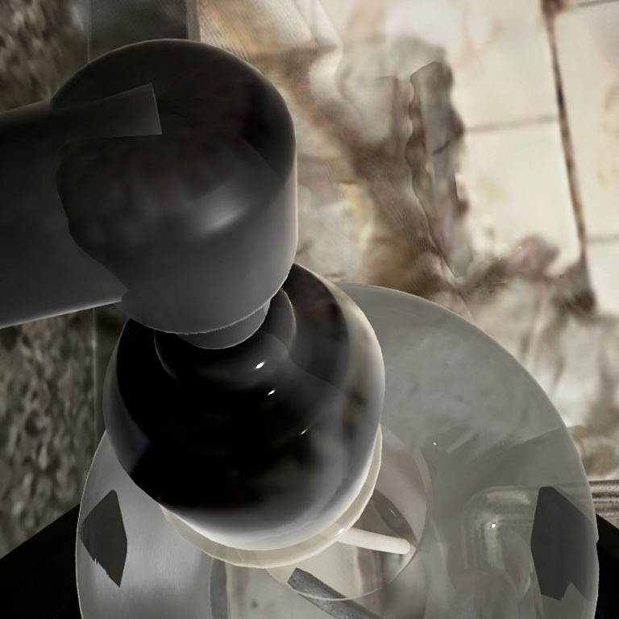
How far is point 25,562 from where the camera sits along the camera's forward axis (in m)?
0.080

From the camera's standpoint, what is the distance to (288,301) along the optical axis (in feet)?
0.172

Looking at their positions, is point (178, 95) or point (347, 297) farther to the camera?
point (347, 297)

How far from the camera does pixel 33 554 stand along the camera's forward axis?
3.22 inches

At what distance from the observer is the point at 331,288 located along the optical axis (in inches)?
2.41

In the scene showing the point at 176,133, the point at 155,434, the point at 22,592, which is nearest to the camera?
the point at 176,133

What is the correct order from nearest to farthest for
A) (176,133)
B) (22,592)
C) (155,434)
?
1. (176,133)
2. (155,434)
3. (22,592)

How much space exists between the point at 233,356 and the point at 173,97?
23mm

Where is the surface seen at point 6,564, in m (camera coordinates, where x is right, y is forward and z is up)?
(-0.039, 0.079, -0.033)

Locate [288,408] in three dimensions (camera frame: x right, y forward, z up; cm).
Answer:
(-0.2, 5.3, -0.8)

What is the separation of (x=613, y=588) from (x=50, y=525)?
77 millimetres

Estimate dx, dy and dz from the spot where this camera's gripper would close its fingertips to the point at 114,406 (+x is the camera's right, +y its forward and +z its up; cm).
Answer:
(-2.1, -5.0, 2.7)

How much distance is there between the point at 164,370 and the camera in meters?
0.054

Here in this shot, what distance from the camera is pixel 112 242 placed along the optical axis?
0.098 ft

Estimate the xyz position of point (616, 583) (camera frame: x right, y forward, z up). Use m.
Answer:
(0.038, 0.077, -0.034)

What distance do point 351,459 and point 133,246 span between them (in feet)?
0.115

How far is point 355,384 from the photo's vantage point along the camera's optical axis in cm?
5.6

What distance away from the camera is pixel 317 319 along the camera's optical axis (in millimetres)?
56

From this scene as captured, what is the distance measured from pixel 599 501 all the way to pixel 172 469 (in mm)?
311

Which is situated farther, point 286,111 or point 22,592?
point 22,592

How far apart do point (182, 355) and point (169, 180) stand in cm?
2.3

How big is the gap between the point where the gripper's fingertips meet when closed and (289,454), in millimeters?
60

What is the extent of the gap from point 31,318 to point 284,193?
1.6 cm

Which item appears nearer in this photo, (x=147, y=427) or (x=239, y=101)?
(x=239, y=101)

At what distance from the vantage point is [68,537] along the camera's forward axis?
0.286 ft
